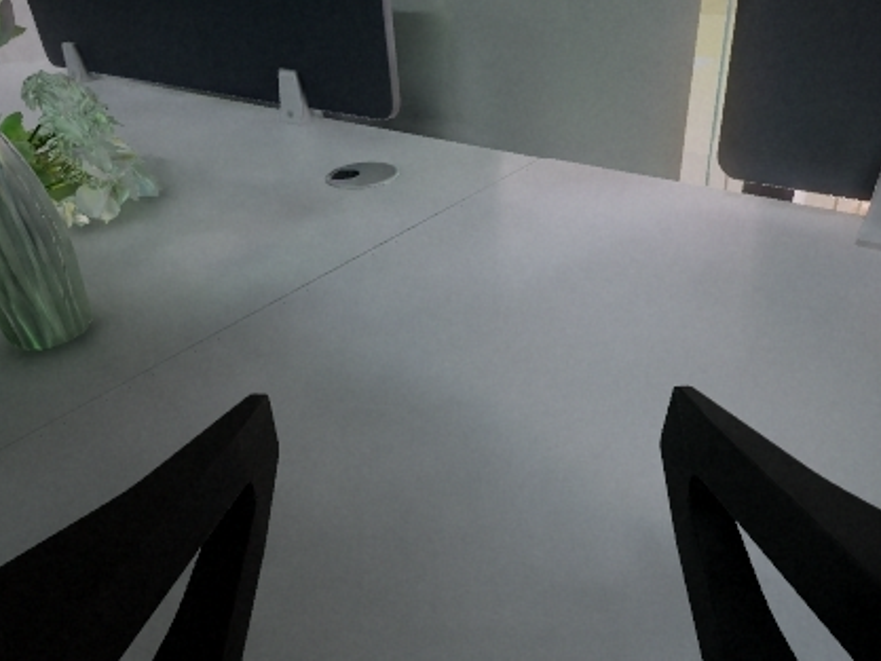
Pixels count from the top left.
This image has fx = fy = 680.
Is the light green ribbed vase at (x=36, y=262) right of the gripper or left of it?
To grasp the light green ribbed vase at (x=36, y=262), the jaws have to slide left.
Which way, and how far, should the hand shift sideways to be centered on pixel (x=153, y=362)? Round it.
The horizontal offset in the image from the tool tip to pixel (x=153, y=362) is 18 cm to the left.
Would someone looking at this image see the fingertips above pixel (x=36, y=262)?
No.
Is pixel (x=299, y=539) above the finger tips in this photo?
No.
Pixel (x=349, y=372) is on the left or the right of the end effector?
From the hand's current position, pixel (x=349, y=372) is to the left.
